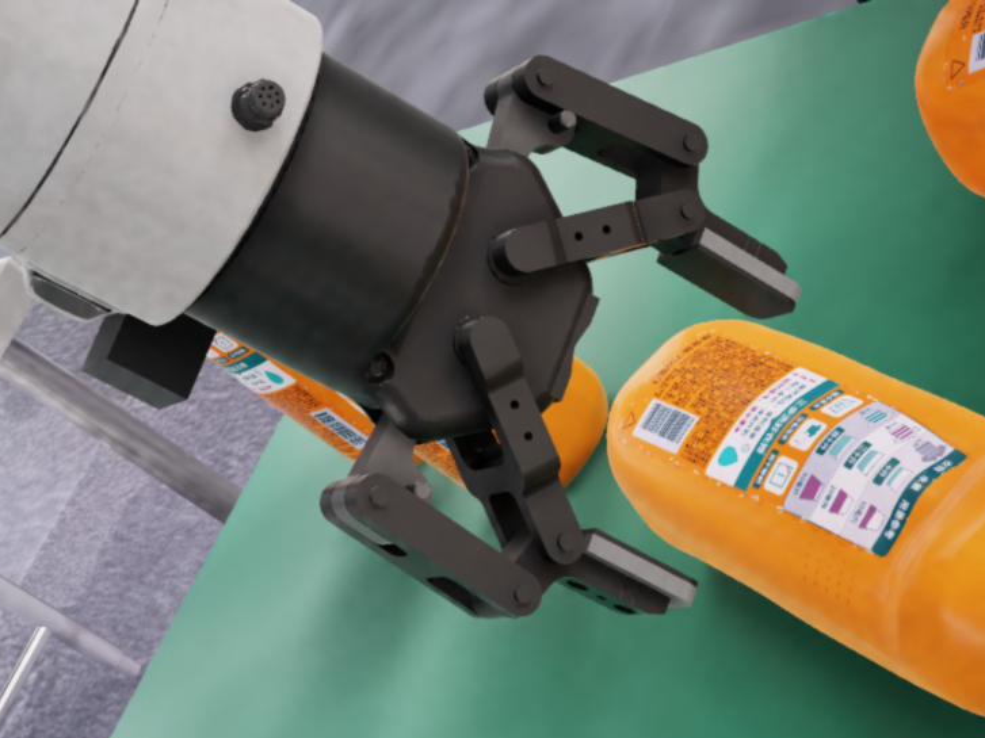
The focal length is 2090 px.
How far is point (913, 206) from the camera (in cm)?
84.6
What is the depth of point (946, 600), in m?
0.60
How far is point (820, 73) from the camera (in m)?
0.96
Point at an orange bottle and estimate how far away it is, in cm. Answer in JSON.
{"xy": [972, 612], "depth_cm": 59.6}
